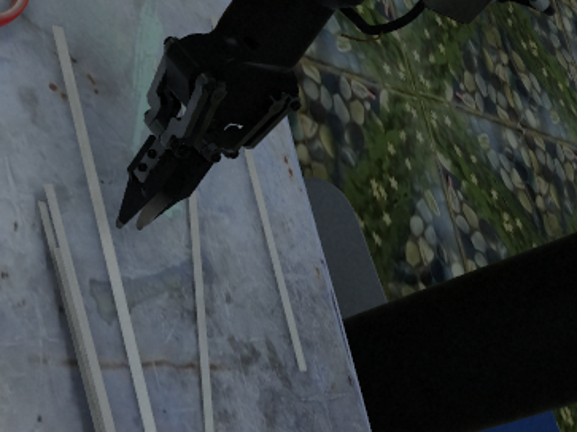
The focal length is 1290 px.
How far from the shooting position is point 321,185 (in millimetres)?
1448

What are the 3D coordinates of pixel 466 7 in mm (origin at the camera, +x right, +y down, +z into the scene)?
(87, -102, 639)

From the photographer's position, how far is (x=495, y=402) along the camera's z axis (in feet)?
3.44

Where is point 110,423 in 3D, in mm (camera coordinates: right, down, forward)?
(-97, 113, 699)

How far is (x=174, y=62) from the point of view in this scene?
685 millimetres

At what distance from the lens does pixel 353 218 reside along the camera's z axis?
1.48 metres

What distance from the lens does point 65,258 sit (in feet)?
2.37

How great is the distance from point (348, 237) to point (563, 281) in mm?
475

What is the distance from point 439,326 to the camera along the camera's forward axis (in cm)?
106.0

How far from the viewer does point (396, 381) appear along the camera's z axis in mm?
1078

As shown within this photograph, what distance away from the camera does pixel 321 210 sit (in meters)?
1.43

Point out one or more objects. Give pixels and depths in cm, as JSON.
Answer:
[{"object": "white strip", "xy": [58, 37], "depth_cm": 80.1}]
